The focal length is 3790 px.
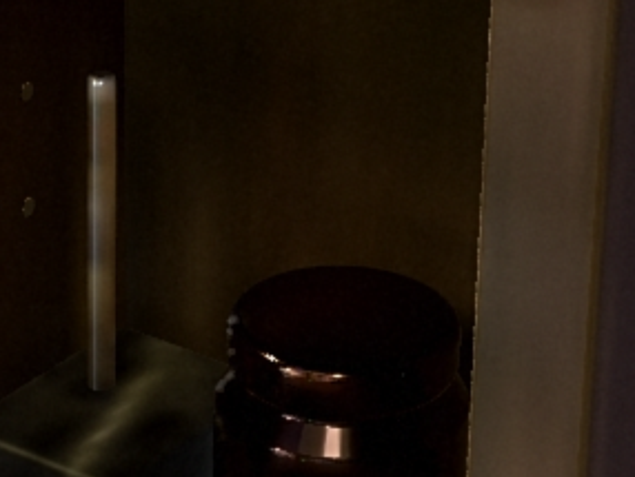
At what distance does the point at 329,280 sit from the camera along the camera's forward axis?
0.89 meters

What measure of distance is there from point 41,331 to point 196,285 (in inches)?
1.66

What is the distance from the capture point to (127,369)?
956 mm

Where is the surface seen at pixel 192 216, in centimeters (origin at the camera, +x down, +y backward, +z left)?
(-0.6, -97.0, 3.2)

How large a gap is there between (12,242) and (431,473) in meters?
0.14

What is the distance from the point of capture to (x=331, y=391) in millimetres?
854

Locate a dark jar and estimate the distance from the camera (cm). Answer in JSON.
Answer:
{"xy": [320, 458], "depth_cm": 85.9}

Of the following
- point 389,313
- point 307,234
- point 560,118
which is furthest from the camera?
point 307,234

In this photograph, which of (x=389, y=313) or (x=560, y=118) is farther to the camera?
(x=389, y=313)

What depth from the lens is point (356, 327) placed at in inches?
34.24

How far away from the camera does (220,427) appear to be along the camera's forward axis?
2.876 ft

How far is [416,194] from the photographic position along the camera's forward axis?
92.4 cm

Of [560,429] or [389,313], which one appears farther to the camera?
[389,313]

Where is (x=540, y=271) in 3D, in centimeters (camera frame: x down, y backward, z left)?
(0.4, -42.5, -2.5)

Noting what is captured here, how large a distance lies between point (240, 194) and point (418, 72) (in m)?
0.07

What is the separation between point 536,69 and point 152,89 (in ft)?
1.81

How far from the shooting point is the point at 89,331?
0.94 m

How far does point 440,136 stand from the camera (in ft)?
2.99
